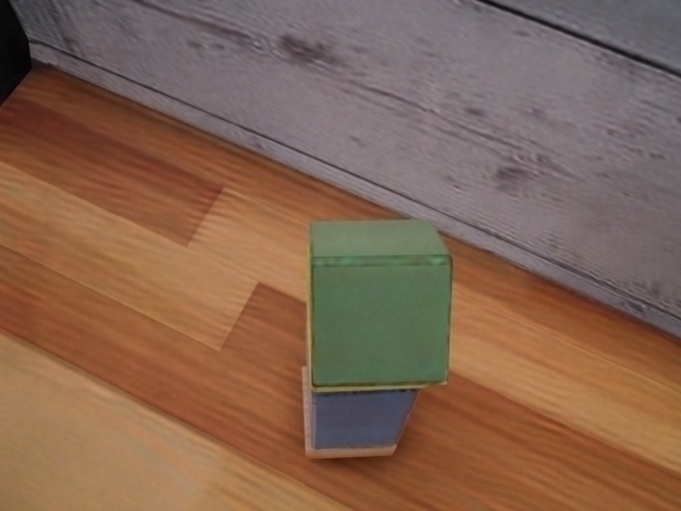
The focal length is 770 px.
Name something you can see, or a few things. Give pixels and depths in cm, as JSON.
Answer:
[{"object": "green block", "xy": [394, 275], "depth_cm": 15.8}]

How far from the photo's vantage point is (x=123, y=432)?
26.3cm

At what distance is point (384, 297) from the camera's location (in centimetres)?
15.9

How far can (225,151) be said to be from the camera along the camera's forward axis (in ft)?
1.022

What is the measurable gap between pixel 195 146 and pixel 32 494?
14.4cm

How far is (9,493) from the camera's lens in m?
0.253

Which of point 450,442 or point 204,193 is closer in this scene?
point 450,442

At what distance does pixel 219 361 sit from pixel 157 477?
0.146 ft

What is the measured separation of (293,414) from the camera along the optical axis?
26.8 cm

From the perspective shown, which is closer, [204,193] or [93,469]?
[93,469]

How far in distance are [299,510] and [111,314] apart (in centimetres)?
9.8

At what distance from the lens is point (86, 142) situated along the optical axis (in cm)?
31.1

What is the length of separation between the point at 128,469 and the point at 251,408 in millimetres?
45

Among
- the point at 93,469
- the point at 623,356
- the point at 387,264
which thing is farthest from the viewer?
the point at 623,356

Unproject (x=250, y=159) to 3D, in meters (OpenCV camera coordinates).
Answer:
(-0.036, -0.039, 0.310)

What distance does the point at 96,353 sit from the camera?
10.81 inches

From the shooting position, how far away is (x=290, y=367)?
27.5cm

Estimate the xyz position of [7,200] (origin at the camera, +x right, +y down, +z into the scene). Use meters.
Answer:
(-0.131, -0.022, 0.299)
